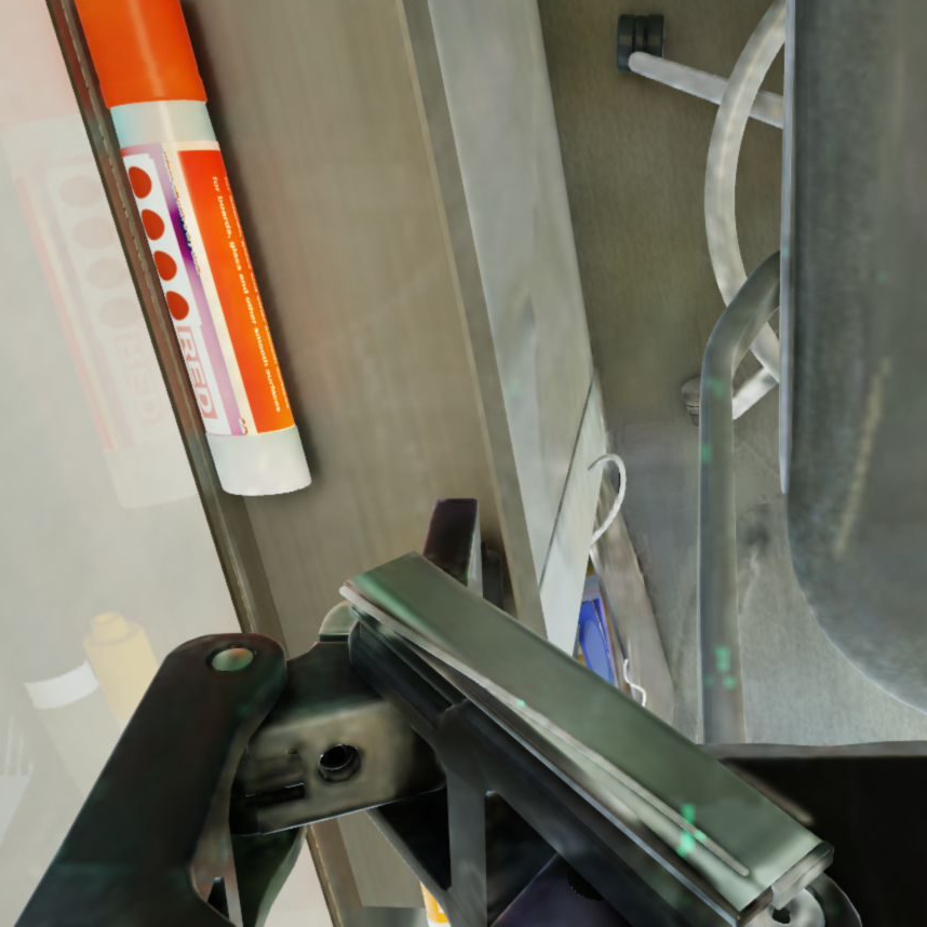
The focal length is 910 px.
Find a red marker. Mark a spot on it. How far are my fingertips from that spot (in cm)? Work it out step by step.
Where the fingertips would meet: pixel (700, 519), depth: about 16.8 cm
Red marker: pixel (210, 335), depth: about 21.9 cm
Ahead = object depth - fingertip depth = 21.9 - 16.8 = 5.1 cm
Right of the fingertips: about -10.9 cm
Down from the fingertips: about -3.8 cm
Straight-line distance = sqrt(ahead^2 + right^2 + down^2) = sqrt(5.1^2 + (-10.9)^2 + (-3.8)^2) = 12.6 cm
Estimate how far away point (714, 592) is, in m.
0.297
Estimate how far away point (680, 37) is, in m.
1.018
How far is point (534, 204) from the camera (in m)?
0.832
